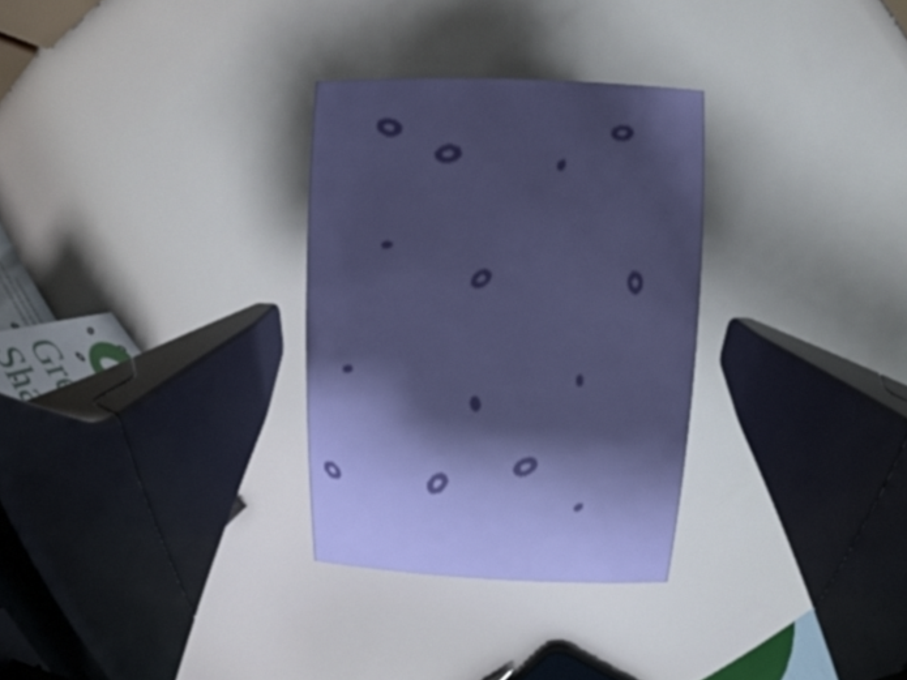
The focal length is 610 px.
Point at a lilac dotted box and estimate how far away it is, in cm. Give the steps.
Position in the image: (491, 364)
Edges: (305, 321), (696, 336)
Size in pixels = sqrt((696 - 305)**2 + (336 - 321)**2) = 391 px
True size ~ 8.3 cm
Depth = focal length * true size / size in pixels = 610 * 8.3 / 391 = 12.9 cm
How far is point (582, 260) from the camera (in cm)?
12.2
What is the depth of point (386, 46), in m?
0.264
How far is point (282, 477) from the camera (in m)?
0.283
